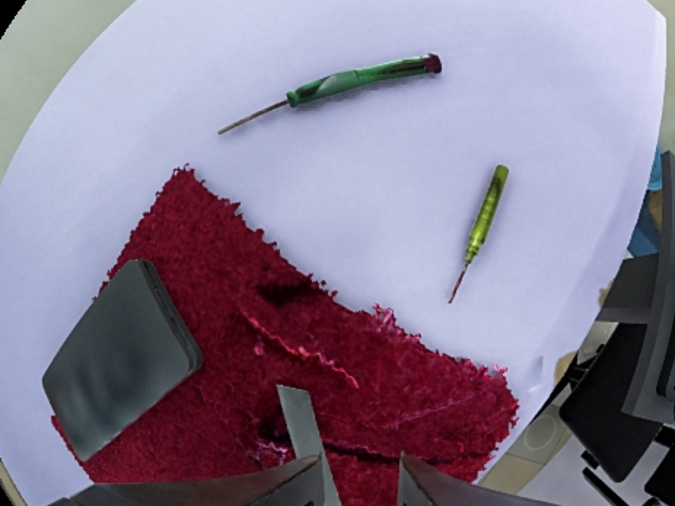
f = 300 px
In the end effector's own frame, reaching the small yellow-green screwdriver at x=478, y=226 takes a move of 5.8 centimetres right, 9.3 centimetres up and 5.4 centimetres forward.
Seen from the wrist camera, the dark grey rounded slab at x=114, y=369 is offset from the fingertips by 14.5 centimetres left.
To bring the tool in line with pixel x=257, y=5, nudge it left.
Depth aside, aligning with pixel x=487, y=392 needs a move of 6.3 centimetres right and 0.6 centimetres up.
To point right at pixel x=145, y=166, I need to shift 14.9 centimetres left and 13.9 centimetres up.
Aligning the fingers with the dark grey rounded slab, as seen in the wrist camera, takes a vertical move of 1.0 centimetres up.
